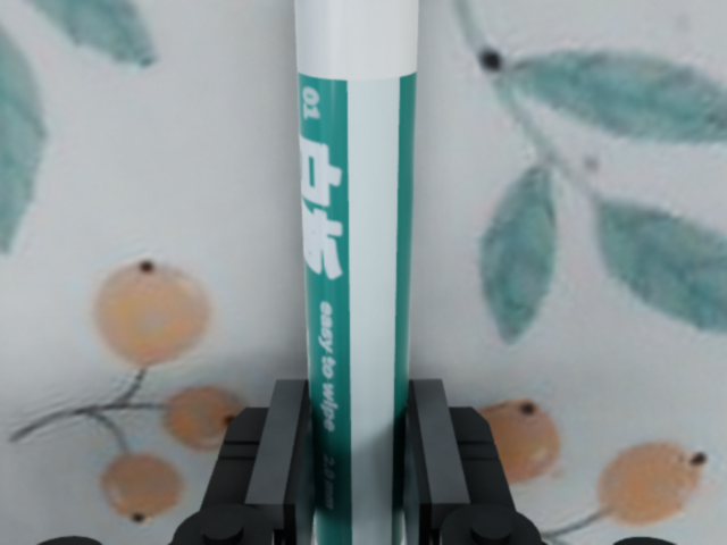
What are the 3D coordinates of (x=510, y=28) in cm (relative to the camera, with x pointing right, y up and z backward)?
(2.5, 4.2, -13.1)

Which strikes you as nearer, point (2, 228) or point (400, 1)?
point (400, 1)

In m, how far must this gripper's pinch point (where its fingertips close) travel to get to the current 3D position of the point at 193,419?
0.043

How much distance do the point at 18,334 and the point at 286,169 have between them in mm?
63

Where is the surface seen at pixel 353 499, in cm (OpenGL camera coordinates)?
(-0.2, -3.7, -12.4)

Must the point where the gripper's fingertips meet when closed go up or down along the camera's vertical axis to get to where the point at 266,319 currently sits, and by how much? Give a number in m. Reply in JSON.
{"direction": "up", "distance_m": 0.021}

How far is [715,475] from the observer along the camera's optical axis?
163 millimetres

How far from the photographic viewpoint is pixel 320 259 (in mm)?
108

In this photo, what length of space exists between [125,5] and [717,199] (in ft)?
0.368

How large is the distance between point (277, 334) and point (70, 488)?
58mm

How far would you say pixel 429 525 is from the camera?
0.328 feet

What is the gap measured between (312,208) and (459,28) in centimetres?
4.8

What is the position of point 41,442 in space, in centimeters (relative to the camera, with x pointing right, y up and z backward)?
(-6.7, -3.5, -15.7)

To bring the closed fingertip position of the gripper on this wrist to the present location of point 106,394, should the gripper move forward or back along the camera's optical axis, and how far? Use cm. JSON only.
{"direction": "forward", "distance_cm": 2.4}

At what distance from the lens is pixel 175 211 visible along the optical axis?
141mm

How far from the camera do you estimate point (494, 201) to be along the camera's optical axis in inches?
5.58

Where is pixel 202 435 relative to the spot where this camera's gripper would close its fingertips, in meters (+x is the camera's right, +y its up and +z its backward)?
(-0.033, -0.004, -0.027)

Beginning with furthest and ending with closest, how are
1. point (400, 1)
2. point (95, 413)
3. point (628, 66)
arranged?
point (95, 413)
point (628, 66)
point (400, 1)

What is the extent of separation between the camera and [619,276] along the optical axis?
147mm

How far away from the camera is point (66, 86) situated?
0.438ft

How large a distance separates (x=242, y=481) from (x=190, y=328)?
4.7cm

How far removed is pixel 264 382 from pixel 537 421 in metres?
0.057

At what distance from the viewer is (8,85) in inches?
5.24

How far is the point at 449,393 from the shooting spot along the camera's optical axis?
155 mm

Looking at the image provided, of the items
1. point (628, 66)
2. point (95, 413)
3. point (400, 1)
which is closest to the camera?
point (400, 1)

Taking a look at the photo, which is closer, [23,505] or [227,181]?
[227,181]

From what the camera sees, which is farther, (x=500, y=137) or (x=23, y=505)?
(x=23, y=505)
